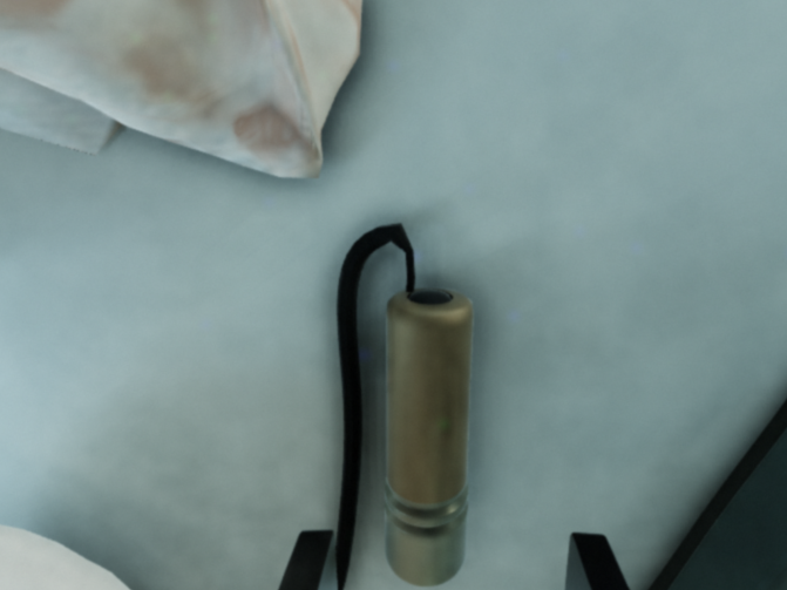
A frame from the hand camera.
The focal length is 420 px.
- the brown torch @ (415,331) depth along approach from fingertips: 2.6 cm
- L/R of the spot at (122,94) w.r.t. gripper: left
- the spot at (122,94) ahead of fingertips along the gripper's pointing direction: 2.2 cm
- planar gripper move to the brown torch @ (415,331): 0.8 cm to the left / 4.2 cm up
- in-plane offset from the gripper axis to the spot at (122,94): 7.2 cm to the left / 9.9 cm up
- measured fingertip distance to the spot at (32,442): 15.0 cm
